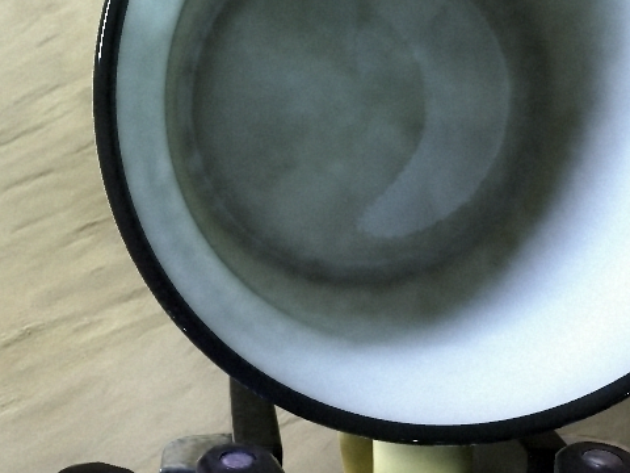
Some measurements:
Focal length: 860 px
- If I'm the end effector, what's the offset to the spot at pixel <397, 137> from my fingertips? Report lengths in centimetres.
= 1.2 right, 4.7 up, 3.3 forward
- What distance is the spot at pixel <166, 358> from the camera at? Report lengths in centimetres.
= 20.8
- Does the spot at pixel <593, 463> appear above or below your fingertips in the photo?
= below
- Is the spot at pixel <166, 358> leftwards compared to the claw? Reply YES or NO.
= YES
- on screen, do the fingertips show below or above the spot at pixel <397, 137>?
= below
